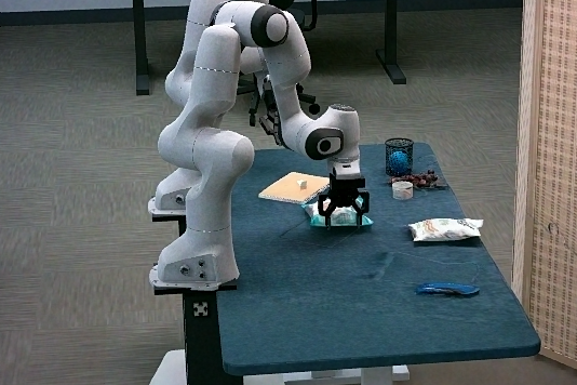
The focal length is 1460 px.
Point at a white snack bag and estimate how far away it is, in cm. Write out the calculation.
Pixel: (448, 230)
Endpoints: (410, 229), (478, 229)
Size in the image = 478 − 410 = 68 px
Actual size ≈ 18.4 cm
Depth = focal length × actual size / size in the image = 1460 × 18.4 / 68 = 395.1 cm
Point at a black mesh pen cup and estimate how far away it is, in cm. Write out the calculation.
Pixel: (391, 172)
Endpoints: (386, 157), (412, 157)
Size in the image = 412 − 386 = 26 px
Actual size ≈ 7.9 cm
Depth = focal length × actual size / size in the image = 1460 × 7.9 / 26 = 443.6 cm
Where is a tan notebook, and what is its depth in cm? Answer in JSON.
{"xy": [297, 194], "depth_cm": 420.5}
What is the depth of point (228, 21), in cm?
353.2
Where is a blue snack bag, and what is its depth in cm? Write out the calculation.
Pixel: (430, 290)
Endpoints: (418, 287), (477, 291)
Size in the image = √((477 − 418)² + (291 − 287)²) = 59 px
Actual size ≈ 14.5 cm
Depth = focal length × actual size / size in the image = 1460 × 14.5 / 59 = 358.8 cm
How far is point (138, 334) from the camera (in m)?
5.069
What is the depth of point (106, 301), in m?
5.334
